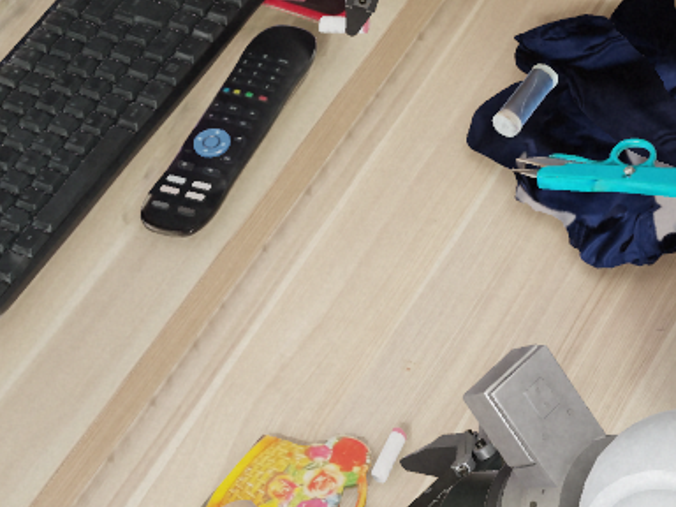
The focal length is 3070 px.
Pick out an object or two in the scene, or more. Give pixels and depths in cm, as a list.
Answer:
- flower basket card [273, 483]: 190.3 cm
- teal thread snips [618, 180]: 201.3 cm
- remote control [189, 196]: 195.8 cm

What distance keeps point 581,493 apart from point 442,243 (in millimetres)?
649

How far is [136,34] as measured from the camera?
206.4cm

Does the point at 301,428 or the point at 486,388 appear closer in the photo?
the point at 486,388

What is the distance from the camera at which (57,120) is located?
201.2cm

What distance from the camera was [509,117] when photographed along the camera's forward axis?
6.756 ft

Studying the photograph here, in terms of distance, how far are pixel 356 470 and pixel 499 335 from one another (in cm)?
14.3

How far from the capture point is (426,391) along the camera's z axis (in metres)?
1.95

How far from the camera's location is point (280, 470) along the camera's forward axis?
1.91 meters

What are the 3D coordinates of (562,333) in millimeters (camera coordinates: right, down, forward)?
(144, 51, 1970)

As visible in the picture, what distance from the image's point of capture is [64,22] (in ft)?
6.82

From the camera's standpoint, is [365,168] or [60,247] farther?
[365,168]

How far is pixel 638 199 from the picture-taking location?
2022mm

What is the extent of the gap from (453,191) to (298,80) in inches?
5.43

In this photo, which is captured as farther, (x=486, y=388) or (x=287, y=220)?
(x=287, y=220)

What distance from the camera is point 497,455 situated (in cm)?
154.0

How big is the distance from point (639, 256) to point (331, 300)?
8.05 inches

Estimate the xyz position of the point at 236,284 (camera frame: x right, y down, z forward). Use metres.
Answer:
(-0.067, 0.020, 2.038)
